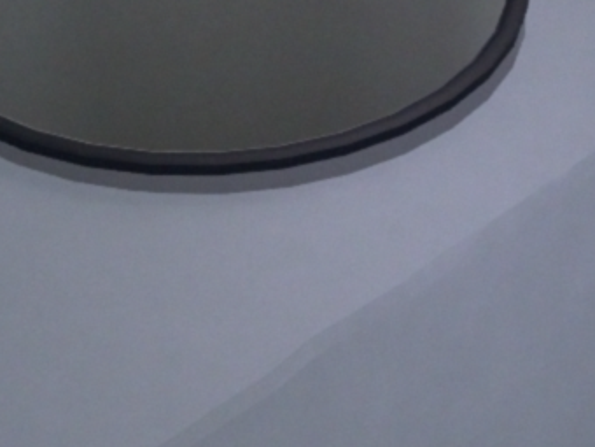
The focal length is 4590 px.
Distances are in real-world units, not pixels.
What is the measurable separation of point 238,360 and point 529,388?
0.110 ft

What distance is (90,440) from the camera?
32.3 centimetres

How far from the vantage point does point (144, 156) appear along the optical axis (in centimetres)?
34.5

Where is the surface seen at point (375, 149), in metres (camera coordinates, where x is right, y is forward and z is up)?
(0.006, 0.349, 0.006)

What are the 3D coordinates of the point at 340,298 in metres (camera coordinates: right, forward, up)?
(0.003, 0.336, -0.005)

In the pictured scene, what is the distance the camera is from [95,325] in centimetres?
33.4

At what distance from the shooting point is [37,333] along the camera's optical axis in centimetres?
33.3

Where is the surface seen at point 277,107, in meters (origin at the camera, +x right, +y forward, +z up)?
(-0.002, 0.400, 0.010)

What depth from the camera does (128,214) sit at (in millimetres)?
345

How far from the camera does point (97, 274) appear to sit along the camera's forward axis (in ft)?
1.112

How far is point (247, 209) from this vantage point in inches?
13.59

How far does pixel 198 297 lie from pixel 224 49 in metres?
0.064

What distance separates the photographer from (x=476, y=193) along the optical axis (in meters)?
0.346

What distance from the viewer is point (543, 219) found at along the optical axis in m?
0.347
